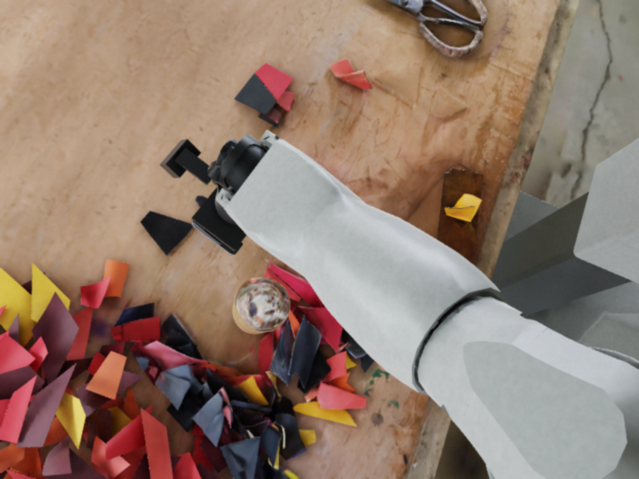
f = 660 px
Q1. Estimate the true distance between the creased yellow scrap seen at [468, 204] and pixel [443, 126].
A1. About 5.2 inches.

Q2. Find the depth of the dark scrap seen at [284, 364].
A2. Maybe 34.3 inches.

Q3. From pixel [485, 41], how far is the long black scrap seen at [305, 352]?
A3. Estimated: 23.3 inches.

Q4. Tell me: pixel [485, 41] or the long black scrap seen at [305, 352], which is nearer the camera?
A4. The long black scrap seen at [305, 352], it seems.

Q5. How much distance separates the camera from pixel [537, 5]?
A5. The depth is 43.8 inches.

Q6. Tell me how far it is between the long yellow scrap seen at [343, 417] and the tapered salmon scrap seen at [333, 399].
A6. My estimate is 1.1 inches.

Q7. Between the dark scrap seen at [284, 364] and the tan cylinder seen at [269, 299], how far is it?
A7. My estimate is 5.0 inches.

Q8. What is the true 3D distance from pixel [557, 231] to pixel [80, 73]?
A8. Straight line: 31.9 inches.

